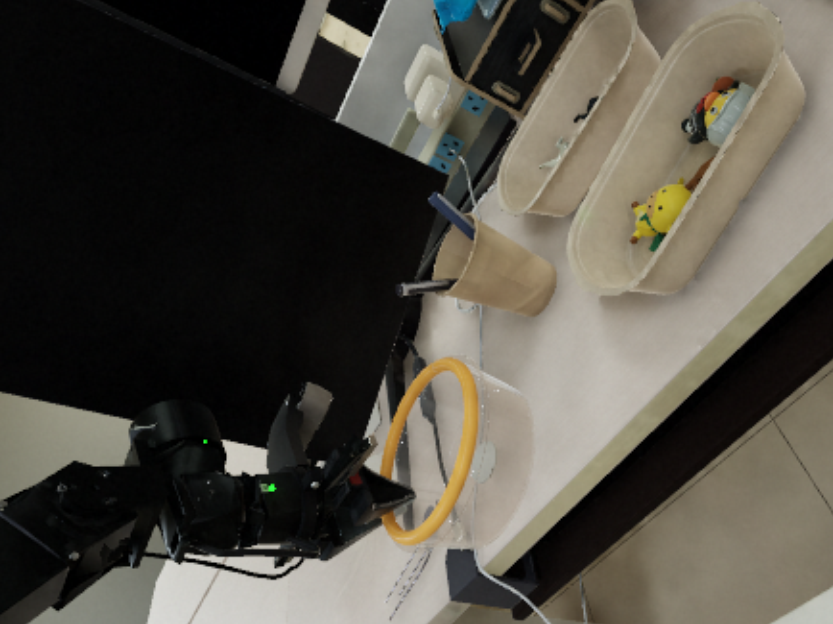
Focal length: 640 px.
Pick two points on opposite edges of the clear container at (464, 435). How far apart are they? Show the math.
True span ≈ 13.4 cm
Edges: (432, 548), (483, 372)
Span in the image = √((483 - 432)² + (548 - 372)²) = 183 px
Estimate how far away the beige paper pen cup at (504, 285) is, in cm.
58.2
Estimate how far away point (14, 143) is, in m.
0.568
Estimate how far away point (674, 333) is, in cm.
42.9
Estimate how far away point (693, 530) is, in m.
1.298
